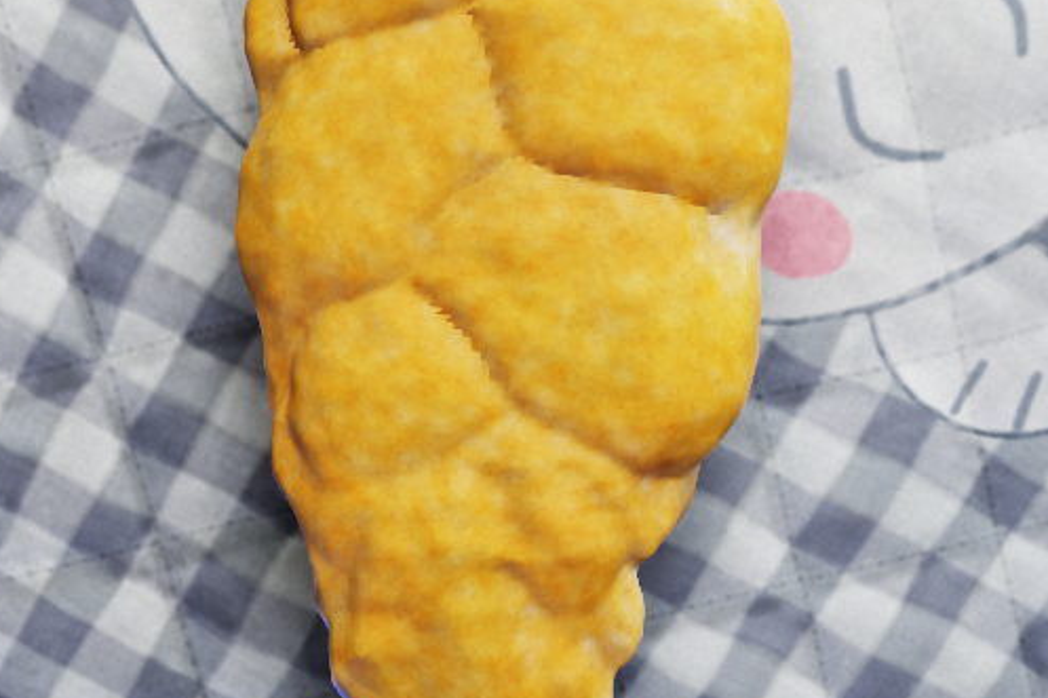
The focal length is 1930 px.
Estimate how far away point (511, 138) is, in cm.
28.0
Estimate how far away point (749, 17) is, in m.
0.279
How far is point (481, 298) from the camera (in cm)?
28.1
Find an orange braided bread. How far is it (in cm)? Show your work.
Pixel: (608, 79)
Endpoints: (240, 267), (761, 289)
Apparent size = sqrt((761 - 240)**2 + (289 - 267)**2) = 521 px
Actual size ~ 7.7 cm
Distance from the camera = focal length * actual size / apparent size = 1930 * 7.7 / 521 = 28.5 cm
